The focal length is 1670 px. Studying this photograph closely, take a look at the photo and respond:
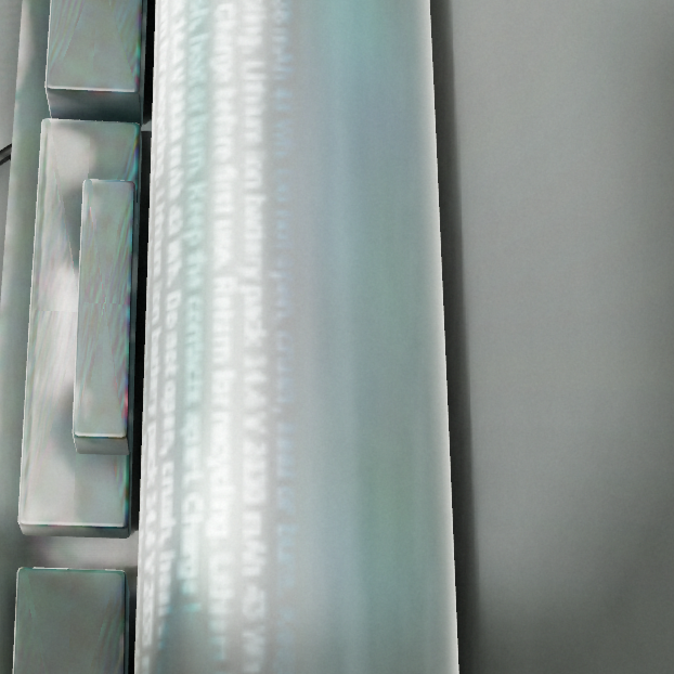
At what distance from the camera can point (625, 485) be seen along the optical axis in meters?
0.15

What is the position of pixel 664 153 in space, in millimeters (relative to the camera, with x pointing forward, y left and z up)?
(160, -31, 17)

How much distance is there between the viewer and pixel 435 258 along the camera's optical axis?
13.8cm

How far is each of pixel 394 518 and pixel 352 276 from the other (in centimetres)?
1.9

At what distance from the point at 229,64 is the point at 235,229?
15 mm

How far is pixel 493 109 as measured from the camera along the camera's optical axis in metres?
0.16

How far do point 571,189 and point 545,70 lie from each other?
0.042 ft

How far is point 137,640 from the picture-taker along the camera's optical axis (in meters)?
0.12

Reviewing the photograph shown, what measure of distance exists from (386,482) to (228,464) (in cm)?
1.2

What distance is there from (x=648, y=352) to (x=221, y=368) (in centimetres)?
4.5

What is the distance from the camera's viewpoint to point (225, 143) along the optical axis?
0.434ft

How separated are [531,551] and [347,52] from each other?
4.5 centimetres

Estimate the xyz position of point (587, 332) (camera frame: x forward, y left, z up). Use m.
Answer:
(0.153, -0.023, 0.001)

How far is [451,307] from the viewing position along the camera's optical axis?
153 mm

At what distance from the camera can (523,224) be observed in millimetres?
157

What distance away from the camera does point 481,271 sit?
0.15 m

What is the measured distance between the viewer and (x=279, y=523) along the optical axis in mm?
122

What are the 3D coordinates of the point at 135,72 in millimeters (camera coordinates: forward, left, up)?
(145, 18, 23)
